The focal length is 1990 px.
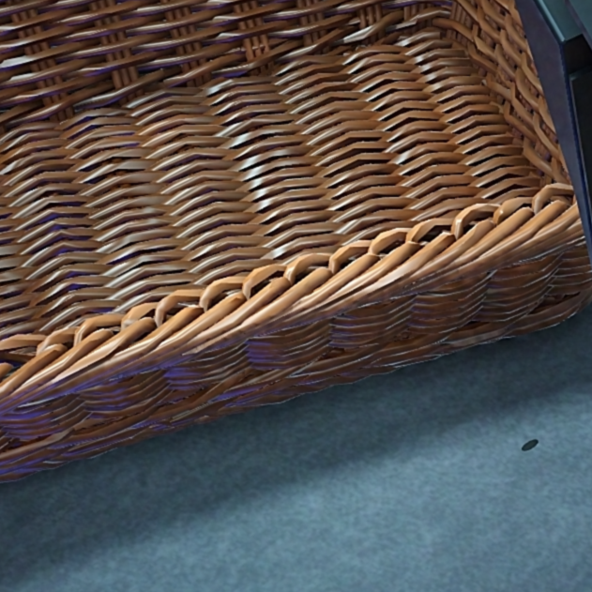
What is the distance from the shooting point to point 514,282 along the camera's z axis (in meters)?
0.49

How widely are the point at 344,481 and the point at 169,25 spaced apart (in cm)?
16.7

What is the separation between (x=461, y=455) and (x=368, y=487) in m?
0.03

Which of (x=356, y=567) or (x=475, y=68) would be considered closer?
(x=356, y=567)

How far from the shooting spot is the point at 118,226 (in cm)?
55.6

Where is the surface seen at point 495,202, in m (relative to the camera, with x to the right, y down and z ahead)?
(0.055, -0.026, 0.547)

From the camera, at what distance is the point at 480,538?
0.48m

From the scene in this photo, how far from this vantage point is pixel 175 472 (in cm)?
51.1

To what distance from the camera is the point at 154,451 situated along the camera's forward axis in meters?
0.52

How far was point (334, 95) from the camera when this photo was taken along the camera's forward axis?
1.925 feet

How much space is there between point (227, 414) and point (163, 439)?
0.063 ft

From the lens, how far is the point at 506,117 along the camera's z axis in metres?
0.57

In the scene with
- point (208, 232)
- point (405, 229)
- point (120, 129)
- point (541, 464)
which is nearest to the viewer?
point (405, 229)

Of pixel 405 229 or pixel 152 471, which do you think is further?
pixel 152 471

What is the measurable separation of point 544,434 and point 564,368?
24 millimetres

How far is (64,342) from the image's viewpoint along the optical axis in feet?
1.50

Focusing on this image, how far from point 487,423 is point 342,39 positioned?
6.03 inches

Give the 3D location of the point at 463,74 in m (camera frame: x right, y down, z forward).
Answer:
(0.050, -0.066, 0.593)

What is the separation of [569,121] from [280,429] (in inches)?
9.21

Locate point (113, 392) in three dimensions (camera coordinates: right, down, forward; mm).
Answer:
(-44, 23, 480)

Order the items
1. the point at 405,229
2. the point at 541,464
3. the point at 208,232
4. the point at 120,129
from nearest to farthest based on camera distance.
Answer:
the point at 405,229
the point at 541,464
the point at 208,232
the point at 120,129

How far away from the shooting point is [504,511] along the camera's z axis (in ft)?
1.60

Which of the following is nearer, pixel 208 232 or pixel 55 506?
pixel 55 506
